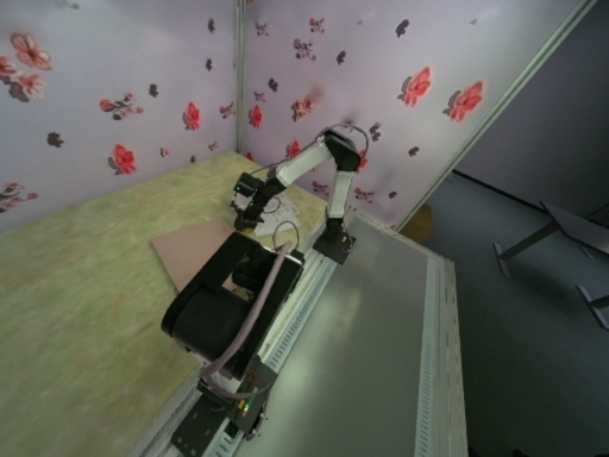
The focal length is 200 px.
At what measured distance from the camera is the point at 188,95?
831 mm

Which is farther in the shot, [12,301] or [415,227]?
[415,227]

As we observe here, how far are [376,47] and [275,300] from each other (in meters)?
0.923

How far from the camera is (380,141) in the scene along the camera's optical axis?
85.8 centimetres

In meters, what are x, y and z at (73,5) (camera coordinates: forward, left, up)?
(0.489, 0.573, 0.552)

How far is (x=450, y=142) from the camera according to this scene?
0.747 meters

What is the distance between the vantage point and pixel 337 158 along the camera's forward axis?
1.837ft

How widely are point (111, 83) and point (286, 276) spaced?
86.8 centimetres

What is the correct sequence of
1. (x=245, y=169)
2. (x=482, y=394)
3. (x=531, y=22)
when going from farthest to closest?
(x=482, y=394)
(x=245, y=169)
(x=531, y=22)

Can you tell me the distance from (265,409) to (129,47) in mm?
1077

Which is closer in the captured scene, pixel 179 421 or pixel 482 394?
pixel 179 421

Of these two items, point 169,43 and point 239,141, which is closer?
point 169,43

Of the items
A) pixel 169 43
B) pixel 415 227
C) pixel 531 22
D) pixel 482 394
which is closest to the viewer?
pixel 531 22

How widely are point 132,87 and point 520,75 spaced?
1.214 meters

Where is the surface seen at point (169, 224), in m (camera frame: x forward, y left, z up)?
(0.728, 0.497, 0.015)

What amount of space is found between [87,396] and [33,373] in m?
0.123

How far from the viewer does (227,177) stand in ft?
3.281

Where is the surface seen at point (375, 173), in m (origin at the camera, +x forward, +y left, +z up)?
(0.940, -0.337, 0.263)

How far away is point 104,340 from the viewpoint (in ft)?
1.523

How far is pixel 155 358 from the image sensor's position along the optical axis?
1.524 ft

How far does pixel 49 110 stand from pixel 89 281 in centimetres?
47.8

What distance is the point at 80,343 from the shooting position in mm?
452

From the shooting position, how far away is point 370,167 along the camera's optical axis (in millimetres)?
936
